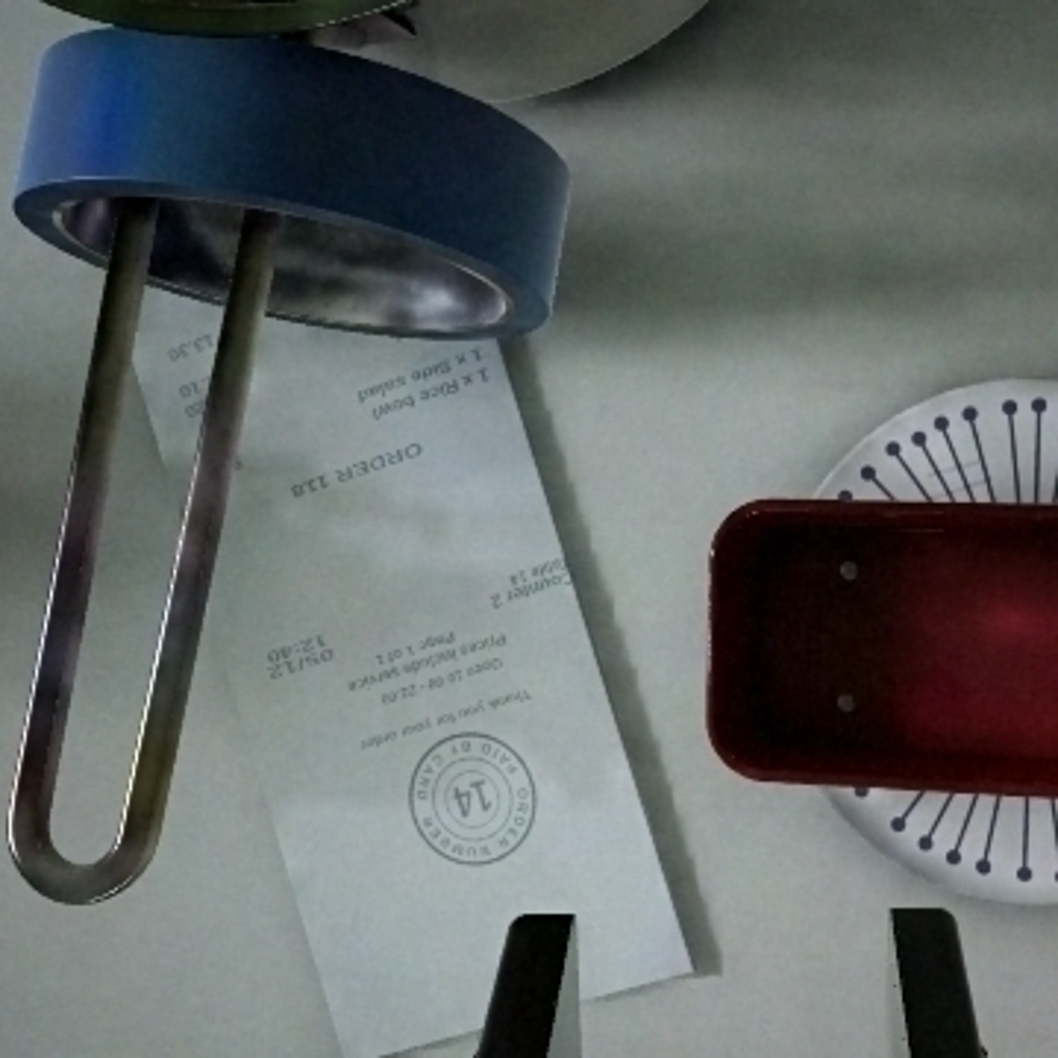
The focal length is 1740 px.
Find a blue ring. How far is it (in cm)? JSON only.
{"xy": [360, 157], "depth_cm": 26.6}
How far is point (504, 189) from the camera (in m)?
0.283
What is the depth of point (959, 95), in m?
0.346
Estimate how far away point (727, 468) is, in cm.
35.7
